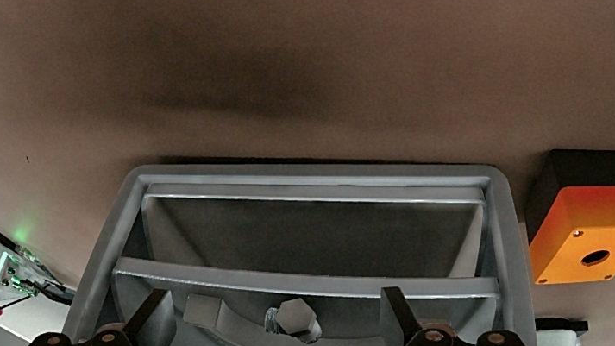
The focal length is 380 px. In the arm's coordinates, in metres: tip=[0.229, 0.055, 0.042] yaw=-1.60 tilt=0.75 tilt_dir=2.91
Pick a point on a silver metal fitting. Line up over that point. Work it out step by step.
Silver metal fitting: at (304, 324)
Where the gripper would land: (319, 111)
Offset right in the image ≈ 0.006 m, ignoring height (the point only appears left of the landing spot because of the viewpoint)
Offset up in the image ≈ -0.085 m
Image right, in the arm's axes = (cos(yaw), sin(yaw)) = (cos(-1.60), sin(-1.60)) = (-0.029, -1.000)
Image up, in the arm's axes = (-sin(yaw), cos(yaw)) = (1.000, -0.029)
Move = offset right * image right + offset up * image up = 0.006 * (-0.029, -1.000) + (-0.085) * (1.000, -0.029) = (-0.085, -0.004) m
Goal = tip + move = (0.229, 0.055) + (-0.085, -0.004) = (0.144, 0.051) m
Distance to move = sqrt((-0.085)^2 + (-0.004)^2) = 0.085 m
Already lined up (within 0.02 m)? 0.085 >= 0.02, so no
